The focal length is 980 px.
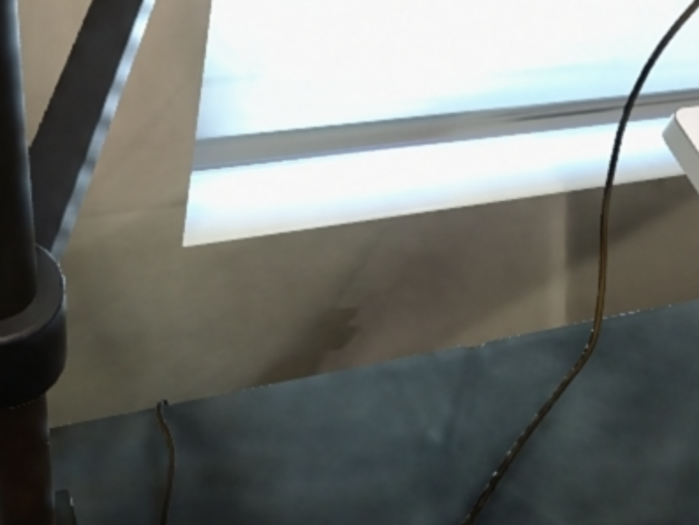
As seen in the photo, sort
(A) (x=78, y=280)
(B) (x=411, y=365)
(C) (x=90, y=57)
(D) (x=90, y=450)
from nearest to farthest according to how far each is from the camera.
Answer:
(C) (x=90, y=57) < (D) (x=90, y=450) < (B) (x=411, y=365) < (A) (x=78, y=280)

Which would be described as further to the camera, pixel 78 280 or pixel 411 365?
pixel 78 280

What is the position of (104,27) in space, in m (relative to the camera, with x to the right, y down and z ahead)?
(-0.097, -0.094, 0.394)

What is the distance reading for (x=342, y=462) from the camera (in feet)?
1.837

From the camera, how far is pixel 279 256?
3.764ft

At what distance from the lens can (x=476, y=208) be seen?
1206 millimetres

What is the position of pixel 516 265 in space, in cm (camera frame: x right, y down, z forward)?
(23.4, 0.4, 136.6)

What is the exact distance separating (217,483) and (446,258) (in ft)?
2.566

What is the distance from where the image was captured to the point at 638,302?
63.81 inches

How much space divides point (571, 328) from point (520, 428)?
0.295ft

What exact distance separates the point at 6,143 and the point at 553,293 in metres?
1.304

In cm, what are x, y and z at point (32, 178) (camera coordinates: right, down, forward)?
(-11.0, -2.9, 34.4)

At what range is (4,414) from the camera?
0.346 meters

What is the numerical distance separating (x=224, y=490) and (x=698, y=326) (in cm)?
34.9

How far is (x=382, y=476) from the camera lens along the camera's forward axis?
1.838 ft

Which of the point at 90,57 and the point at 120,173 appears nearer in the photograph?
the point at 90,57

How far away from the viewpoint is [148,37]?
2.672 ft

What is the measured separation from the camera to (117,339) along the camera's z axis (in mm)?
1178

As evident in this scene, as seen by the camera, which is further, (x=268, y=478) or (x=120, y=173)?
(x=120, y=173)

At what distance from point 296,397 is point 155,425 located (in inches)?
3.27

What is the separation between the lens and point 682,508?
1.933 feet

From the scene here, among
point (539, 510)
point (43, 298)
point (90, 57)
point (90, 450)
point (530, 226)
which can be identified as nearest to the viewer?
point (43, 298)
